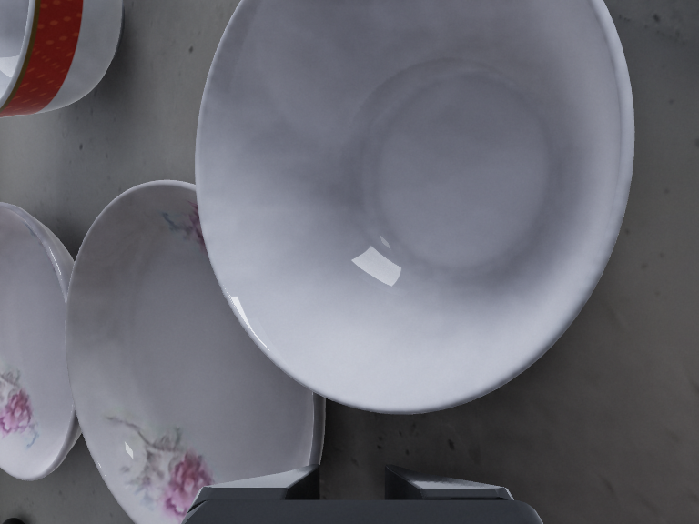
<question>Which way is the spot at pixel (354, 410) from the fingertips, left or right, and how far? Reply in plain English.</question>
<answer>I'd say 0.001 m to the right.</answer>
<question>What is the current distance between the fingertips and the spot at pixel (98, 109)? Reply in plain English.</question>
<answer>roughly 0.224 m</answer>
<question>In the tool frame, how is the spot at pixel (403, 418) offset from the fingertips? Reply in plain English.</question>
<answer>Shift 0.018 m to the right, 0.019 m up and 0.008 m forward.</answer>
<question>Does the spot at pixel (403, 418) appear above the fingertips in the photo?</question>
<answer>Yes.</answer>
